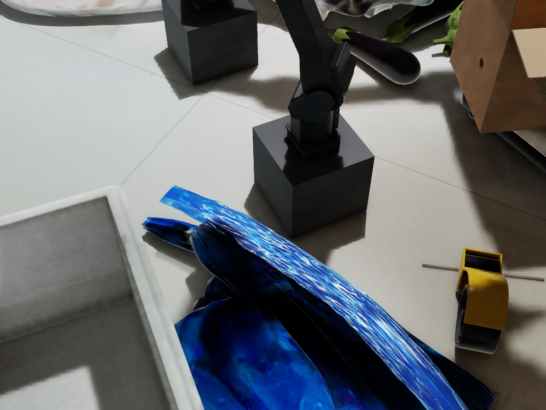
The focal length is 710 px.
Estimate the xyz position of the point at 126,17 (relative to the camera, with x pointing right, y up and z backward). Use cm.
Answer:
(-31.6, 40.2, -153.3)

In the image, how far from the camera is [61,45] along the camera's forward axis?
147.1cm

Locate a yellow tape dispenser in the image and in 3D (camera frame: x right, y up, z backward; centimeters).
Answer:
[488, 289], at (28.8, -11.3, -95.3)

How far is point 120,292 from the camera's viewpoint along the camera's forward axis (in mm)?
1032

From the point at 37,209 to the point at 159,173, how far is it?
0.39m

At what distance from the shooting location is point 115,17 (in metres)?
1.53

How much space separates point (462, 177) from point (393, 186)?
0.402 feet

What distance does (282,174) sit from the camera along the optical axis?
1065mm

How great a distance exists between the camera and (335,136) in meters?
1.07

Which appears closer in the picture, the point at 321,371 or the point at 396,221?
the point at 321,371

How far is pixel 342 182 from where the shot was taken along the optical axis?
1.09 meters

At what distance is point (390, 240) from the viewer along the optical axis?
1138 millimetres

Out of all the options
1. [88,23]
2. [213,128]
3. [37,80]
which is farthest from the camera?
[88,23]

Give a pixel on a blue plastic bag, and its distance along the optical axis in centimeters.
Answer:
[332, 285], 100.1 centimeters

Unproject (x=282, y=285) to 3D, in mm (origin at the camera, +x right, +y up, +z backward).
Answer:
(14, -114, -1007)

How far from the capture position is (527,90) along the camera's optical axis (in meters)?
1.10

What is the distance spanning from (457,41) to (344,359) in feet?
2.00

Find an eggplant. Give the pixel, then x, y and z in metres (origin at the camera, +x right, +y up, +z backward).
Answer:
[377,56], at (0.201, 0.285, -1.371)

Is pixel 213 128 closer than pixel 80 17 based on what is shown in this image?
Yes

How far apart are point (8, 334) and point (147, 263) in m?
0.31
